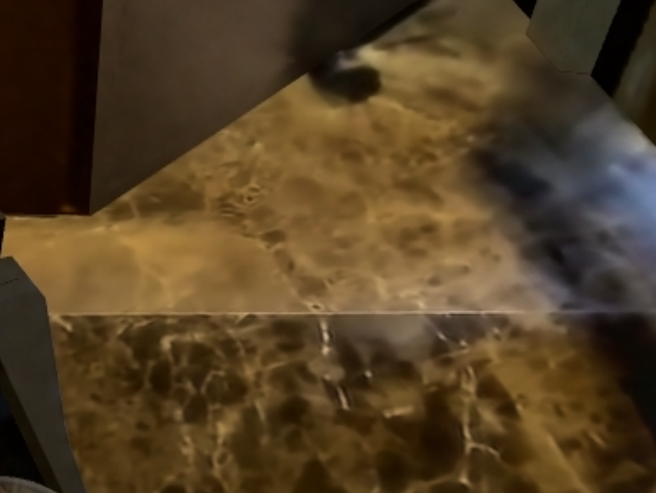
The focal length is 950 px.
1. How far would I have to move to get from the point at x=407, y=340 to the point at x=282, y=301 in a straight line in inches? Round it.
3 inches
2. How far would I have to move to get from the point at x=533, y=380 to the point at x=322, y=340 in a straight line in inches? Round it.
5 inches
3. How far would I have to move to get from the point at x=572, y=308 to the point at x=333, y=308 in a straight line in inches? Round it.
6 inches
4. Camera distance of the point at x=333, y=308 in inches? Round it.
22 inches
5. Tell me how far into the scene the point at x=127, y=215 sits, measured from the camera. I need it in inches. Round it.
23 inches
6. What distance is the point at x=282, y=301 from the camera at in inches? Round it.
22 inches
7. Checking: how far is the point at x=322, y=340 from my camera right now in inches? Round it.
21 inches
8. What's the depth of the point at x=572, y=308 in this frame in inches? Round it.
24 inches
